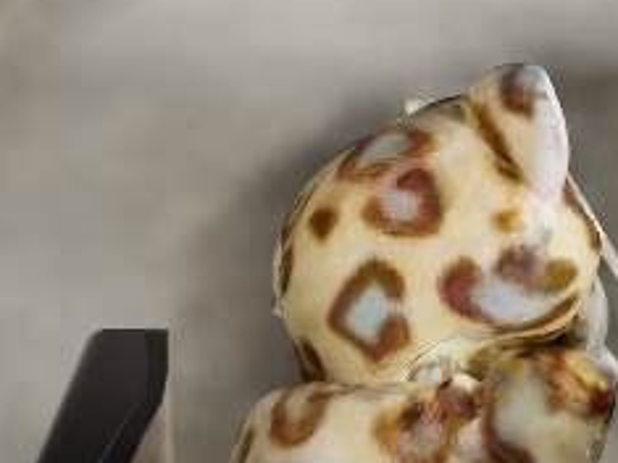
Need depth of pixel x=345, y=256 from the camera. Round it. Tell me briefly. Maybe 15 cm.
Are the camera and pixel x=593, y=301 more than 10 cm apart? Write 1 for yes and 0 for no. 1
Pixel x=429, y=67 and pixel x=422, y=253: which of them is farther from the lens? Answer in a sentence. Pixel x=429, y=67 sits farther back.
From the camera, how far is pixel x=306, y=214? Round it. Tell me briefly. Somewhere near 16 cm.
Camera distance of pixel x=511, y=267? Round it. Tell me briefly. Looks like 15 cm.
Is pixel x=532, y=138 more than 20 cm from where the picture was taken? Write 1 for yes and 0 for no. 0
